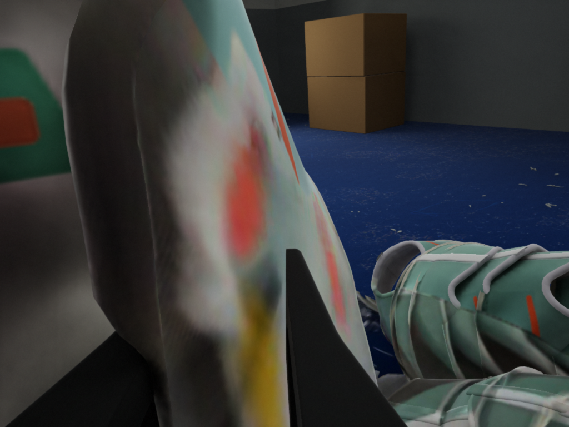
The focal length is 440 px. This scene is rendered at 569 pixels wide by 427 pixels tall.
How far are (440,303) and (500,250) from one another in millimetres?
108

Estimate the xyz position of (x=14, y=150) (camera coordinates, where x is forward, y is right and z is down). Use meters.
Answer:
(0.119, -0.074, -0.017)

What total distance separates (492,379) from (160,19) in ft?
1.54

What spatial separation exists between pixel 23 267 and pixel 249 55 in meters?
0.08

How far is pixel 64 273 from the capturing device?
0.402 ft

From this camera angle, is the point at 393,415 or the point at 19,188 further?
the point at 19,188

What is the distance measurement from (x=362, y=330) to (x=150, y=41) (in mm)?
144

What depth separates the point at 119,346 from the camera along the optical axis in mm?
69

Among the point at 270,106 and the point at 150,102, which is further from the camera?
the point at 270,106

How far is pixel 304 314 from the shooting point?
77 mm

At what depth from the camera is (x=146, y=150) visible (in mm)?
58

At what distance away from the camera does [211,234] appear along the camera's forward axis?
0.08 m

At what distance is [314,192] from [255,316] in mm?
71

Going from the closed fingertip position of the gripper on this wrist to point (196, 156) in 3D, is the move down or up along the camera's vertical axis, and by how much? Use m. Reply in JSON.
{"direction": "up", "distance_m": 0.022}

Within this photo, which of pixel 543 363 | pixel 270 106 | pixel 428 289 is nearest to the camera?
pixel 270 106

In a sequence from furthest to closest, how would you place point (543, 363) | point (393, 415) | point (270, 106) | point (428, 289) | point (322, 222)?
point (428, 289) > point (543, 363) > point (322, 222) > point (270, 106) > point (393, 415)

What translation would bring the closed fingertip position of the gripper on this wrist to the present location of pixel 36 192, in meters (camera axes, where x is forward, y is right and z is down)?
(0.013, -0.059, -0.019)

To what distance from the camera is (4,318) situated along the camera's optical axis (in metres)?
0.11

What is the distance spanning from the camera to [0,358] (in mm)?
113

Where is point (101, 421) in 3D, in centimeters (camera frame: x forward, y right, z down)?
(5.5, -2.3, 2.6)

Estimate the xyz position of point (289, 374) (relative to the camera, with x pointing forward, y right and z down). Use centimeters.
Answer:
(9.4, 0.1, 3.4)

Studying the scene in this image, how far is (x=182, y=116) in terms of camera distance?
2.69 inches

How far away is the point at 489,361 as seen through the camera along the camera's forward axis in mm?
484

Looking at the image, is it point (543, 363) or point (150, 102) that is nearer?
point (150, 102)

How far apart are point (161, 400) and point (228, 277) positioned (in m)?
0.03

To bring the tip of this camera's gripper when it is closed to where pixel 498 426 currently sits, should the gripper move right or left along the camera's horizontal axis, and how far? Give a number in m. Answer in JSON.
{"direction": "right", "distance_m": 0.191}

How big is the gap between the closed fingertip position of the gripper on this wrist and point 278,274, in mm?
9
